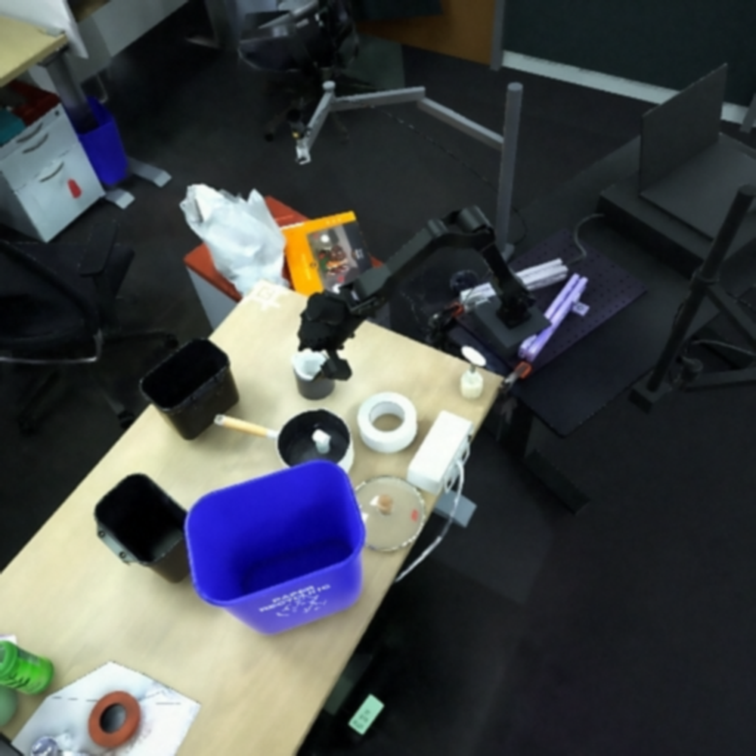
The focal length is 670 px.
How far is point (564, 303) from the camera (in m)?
1.70
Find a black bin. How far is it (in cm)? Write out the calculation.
Location: (180, 383)
Opposite edges: (161, 414), (228, 358)
Size in pixels = sqrt((228 - 161)^2 + (414 - 358)^2) = 87 px
Real size: about 19.6 cm
Depth = focal length * real size / size in pixels = 670 * 19.6 / 87 = 150.9 cm
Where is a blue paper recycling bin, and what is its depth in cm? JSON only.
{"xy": [242, 547], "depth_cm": 131.7}
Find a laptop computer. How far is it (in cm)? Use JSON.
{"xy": [678, 138], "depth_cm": 180.5}
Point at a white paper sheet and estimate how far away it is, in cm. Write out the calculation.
Location: (81, 697)
Opposite edges: (37, 708), (199, 708)
Size in pixels = 199 - 37 = 162 px
Real size: about 31.0 cm
Depth = focal length * real size / size in pixels = 670 * 31.0 / 162 = 128.2 cm
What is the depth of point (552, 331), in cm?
168.9
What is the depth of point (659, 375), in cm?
151.7
